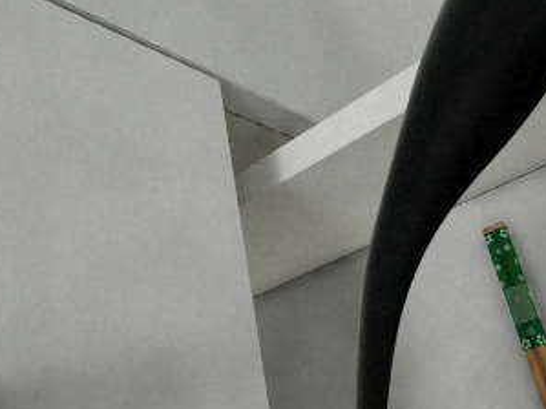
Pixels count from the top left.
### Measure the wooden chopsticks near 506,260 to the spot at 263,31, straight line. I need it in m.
around 0.179 metres

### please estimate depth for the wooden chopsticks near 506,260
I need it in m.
around 0.317 metres

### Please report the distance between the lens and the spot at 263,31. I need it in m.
around 0.311 metres

